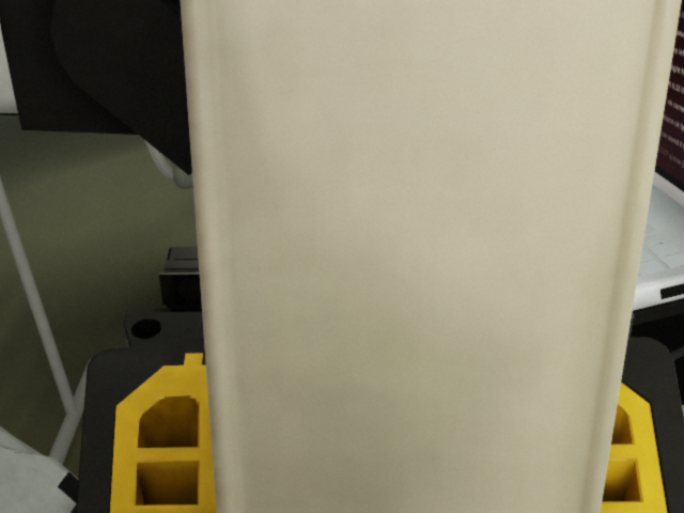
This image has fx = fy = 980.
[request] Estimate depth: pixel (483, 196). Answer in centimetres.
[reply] It's roughly 11.6 centimetres from the lens.
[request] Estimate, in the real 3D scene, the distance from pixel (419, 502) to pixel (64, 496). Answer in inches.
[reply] Looks like 12.0 inches.
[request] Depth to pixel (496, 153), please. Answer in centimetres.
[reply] 11.4 centimetres, roughly.
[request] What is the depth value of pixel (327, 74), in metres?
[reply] 0.109 metres from the camera.
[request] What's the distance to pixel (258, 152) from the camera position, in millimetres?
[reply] 112 millimetres, roughly.
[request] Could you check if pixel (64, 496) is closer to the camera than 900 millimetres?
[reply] yes
